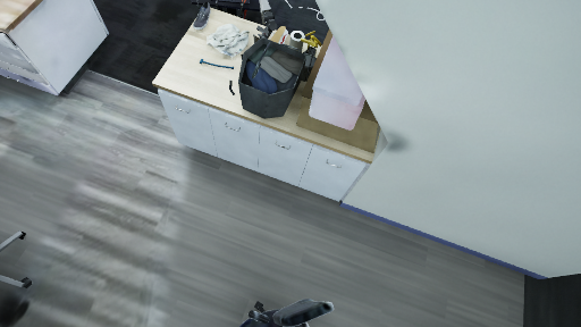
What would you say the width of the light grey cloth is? around 0.26 m
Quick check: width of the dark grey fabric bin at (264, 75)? around 0.38 m
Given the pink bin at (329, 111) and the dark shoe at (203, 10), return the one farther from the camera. the dark shoe
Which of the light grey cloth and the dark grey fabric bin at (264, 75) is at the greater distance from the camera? the light grey cloth
